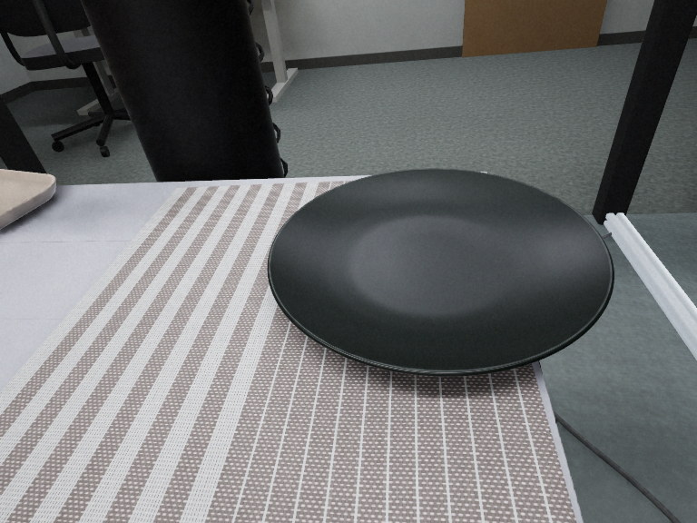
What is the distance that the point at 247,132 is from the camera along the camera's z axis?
471 mm

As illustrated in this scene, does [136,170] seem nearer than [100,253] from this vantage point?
No

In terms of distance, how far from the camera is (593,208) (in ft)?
4.436

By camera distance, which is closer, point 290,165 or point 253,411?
point 253,411

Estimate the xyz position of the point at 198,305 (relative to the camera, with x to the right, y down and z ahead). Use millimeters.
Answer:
(-100, 29, 284)

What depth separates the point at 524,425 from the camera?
19.6cm

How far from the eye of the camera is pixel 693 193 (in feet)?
4.590

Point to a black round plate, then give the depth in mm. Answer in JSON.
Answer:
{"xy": [489, 260], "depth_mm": 276}

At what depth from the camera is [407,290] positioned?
0.855 ft

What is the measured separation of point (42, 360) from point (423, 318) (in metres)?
0.231

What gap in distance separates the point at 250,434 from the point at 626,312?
1.100 metres

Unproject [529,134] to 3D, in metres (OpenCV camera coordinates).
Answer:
(0.803, -0.561, 1.885)

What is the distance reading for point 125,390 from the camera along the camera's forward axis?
0.234m

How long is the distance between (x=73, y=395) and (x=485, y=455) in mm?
218

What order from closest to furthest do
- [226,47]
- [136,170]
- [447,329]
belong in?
[447,329]
[226,47]
[136,170]

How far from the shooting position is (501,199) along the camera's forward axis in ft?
1.041

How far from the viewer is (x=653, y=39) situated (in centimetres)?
100.9

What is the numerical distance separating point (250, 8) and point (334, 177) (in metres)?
0.281
